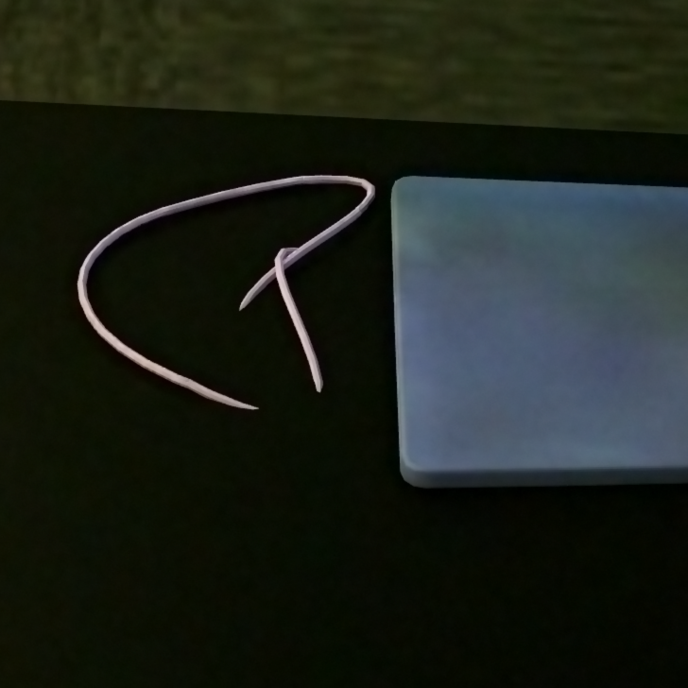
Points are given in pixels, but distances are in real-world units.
* **distance between point [536, 223] and point [597, 634]:** 0.3 metres.
* **point [597, 634] observed depth:** 1.3 metres.
* **camera depth of point [501, 192]:** 1.5 metres.
* **point [686, 658] camera range:** 1.3 metres.
* **point [636, 240] depth from viewpoint:** 1.5 metres.
* **viewer distance to point [281, 239]:** 1.5 metres.
* **point [536, 223] depth estimate:** 1.5 metres.
